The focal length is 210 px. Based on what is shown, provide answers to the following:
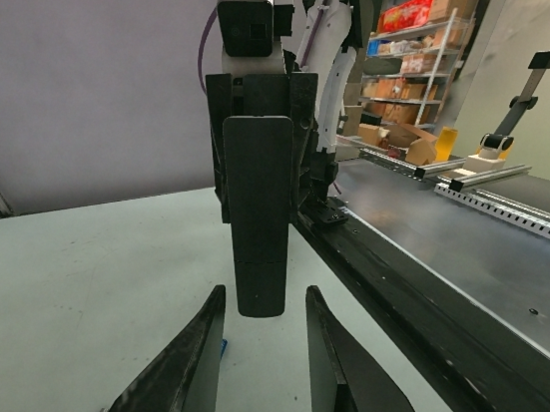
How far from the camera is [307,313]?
0.445 feet

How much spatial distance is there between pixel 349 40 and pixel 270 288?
443 mm

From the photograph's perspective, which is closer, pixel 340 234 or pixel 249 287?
pixel 249 287

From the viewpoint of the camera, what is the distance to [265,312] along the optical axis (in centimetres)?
17.0

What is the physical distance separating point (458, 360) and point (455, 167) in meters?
0.709

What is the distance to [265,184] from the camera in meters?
0.124

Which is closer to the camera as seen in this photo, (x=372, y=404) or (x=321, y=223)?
(x=372, y=404)

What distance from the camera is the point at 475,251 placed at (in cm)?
45.5

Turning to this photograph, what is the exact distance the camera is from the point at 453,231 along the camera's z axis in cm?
51.4

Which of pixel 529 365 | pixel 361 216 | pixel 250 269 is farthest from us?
pixel 361 216

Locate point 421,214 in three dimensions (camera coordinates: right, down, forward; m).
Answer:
(0.384, 0.023, 0.576)

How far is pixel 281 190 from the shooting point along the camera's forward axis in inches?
5.02

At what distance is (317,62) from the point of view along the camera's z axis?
1.058 feet

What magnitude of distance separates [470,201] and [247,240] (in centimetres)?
73.8

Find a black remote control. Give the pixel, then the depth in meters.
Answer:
(253, 157), 0.117 meters

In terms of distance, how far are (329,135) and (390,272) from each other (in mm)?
290

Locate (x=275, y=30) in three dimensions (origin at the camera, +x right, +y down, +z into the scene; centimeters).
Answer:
(0.0, -14.7, 17.6)

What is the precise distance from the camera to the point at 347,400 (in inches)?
2.99
